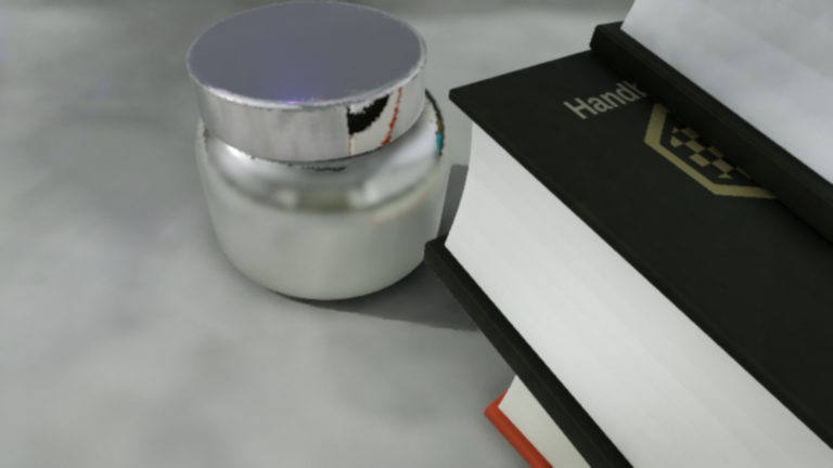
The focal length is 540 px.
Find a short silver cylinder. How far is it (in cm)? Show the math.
Position in the image: (329, 251)
Edge pixels: (211, 216), (447, 183)
Apparent size = √((447 - 211)² + (216 - 183)²) = 238 px
Actual size ≈ 6.7 cm
Depth = focal length × actual size / apparent size = 540 × 6.7 / 238 = 15.2 cm
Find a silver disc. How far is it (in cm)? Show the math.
Position in the image: (272, 98)
Edge pixels: (190, 81), (424, 81)
Apparent size = 424 - 190 = 234 px
Actual size ≈ 5.7 cm
Depth = focal length × actual size / apparent size = 540 × 5.7 / 234 = 13.2 cm
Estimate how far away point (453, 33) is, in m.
0.285
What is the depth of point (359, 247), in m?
0.146
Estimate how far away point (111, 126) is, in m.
0.208
